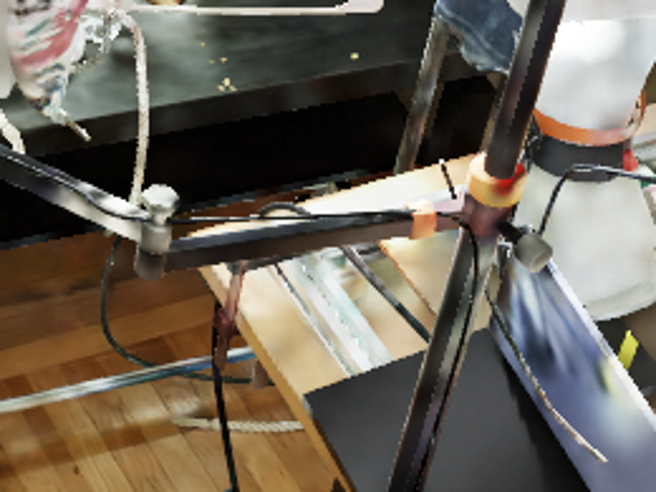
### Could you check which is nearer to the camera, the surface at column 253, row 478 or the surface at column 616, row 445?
The surface at column 616, row 445

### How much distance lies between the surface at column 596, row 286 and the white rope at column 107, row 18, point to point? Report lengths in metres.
About 0.78 metres

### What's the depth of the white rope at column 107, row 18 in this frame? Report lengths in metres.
About 2.70 metres

